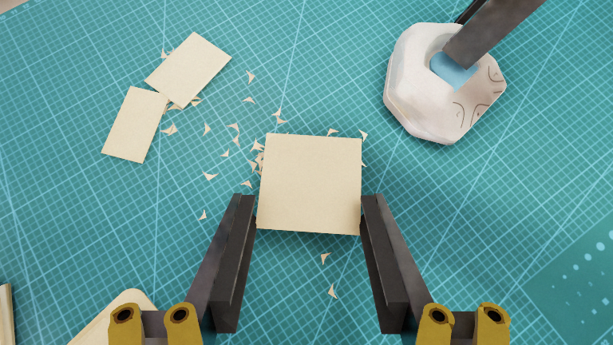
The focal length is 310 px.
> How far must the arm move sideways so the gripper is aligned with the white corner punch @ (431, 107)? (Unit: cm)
8.0 cm to the right.
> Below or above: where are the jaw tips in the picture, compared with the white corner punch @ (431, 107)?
Below.
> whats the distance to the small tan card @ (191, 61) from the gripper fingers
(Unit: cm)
14.8 cm.
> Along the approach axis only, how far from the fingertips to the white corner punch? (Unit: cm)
4.9 cm.
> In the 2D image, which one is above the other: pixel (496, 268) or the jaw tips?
The jaw tips.
